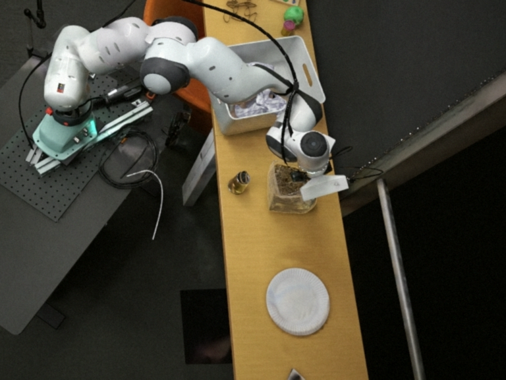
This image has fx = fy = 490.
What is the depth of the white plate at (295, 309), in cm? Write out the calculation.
Real size ~ 22.3 cm
Edge pixels: (297, 268), (297, 334)
Apparent size = 334 - 268 = 66 px
Depth = focal length * real size / apparent size = 490 * 22.3 / 66 = 165.6 cm
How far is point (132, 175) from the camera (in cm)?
173.1
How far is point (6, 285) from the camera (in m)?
1.546
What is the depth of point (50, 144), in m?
1.608
